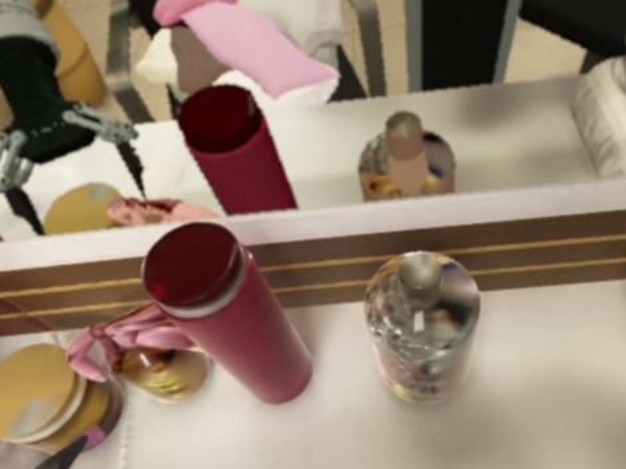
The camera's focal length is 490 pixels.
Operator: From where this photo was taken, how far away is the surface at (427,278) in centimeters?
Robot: 28.6
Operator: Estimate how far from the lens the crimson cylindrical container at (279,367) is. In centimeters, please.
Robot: 36.8
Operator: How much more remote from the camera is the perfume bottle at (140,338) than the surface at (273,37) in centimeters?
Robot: 13.5
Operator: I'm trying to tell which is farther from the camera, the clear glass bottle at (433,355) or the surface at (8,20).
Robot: clear glass bottle at (433,355)
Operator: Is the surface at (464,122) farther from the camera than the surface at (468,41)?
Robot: Yes.
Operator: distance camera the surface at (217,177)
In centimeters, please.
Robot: 33.1
